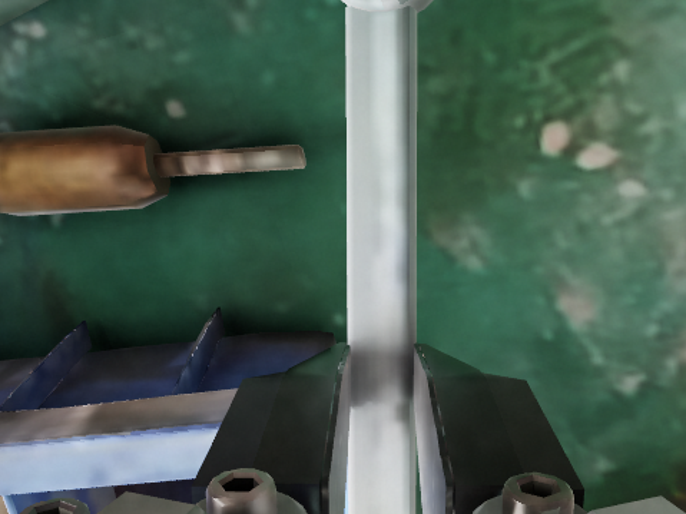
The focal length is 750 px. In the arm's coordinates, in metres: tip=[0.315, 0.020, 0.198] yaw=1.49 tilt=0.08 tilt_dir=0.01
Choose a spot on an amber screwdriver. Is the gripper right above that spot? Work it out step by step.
Amber screwdriver: pixel (88, 179)
Going straight down, the gripper lands at: (376, 184)
Gap right in the image ≈ -0.095 m
Gap up in the image ≈ 0.007 m
Image right, in the arm's axes = (cos(yaw), sin(yaw)) = (cos(1.49), sin(1.49)) = (0.081, 0.997)
Image up, in the arm's axes = (-sin(yaw), cos(yaw)) = (-0.997, 0.081)
Move = gap right * image right + gap up * image up = -0.095 * (0.081, 0.997) + 0.007 * (-0.997, 0.081) = (-0.015, -0.094) m
Goal = tip + move = (0.315, 0.020) + (-0.015, -0.094) = (0.300, -0.074) m
Distance to move = sqrt((-0.015)^2 + (-0.094)^2) = 0.095 m
Lined up (within 0.02 m)? 0.095 >= 0.02, so no
